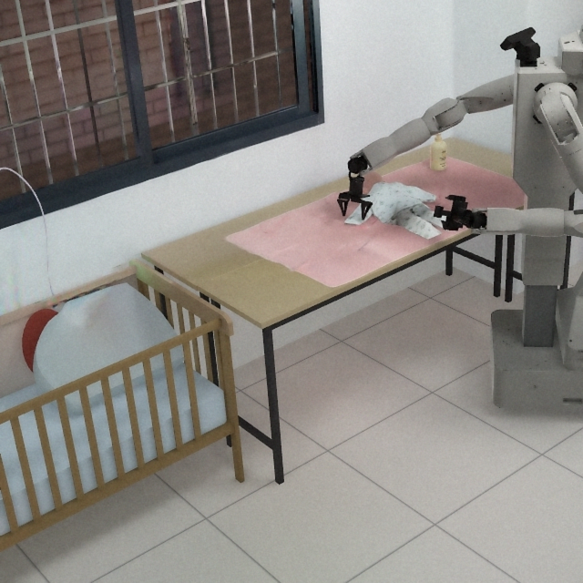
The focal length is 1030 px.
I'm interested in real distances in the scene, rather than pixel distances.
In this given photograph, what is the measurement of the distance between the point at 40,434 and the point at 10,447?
1.047 ft

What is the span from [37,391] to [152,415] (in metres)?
0.558

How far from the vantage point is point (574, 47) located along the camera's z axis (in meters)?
3.655

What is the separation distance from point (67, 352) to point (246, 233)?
0.903m

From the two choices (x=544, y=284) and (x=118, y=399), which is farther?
(x=544, y=284)

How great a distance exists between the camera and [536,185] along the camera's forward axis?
391.2 cm

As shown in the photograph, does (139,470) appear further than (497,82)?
No

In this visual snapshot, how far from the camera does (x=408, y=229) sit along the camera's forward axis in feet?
13.724

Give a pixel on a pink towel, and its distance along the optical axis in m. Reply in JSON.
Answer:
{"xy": [305, 233], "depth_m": 4.215}

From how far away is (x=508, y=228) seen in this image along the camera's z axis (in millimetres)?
3756

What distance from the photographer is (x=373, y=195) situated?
4.333m

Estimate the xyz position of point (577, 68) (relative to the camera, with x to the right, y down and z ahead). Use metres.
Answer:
(1.019, -0.792, 3.650)

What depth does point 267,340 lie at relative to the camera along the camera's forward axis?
12.061ft

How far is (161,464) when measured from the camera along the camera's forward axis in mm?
3721

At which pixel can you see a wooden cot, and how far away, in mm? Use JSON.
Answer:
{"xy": [10, 379], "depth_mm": 3904}

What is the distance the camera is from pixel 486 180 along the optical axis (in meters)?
4.584

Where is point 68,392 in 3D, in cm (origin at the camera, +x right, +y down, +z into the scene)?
(-72.7, 32.9, 335.1)

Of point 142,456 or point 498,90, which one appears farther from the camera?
point 498,90

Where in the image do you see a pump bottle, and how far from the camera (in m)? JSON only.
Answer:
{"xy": [435, 154], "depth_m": 4.683}

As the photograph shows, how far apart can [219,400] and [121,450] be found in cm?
42.2
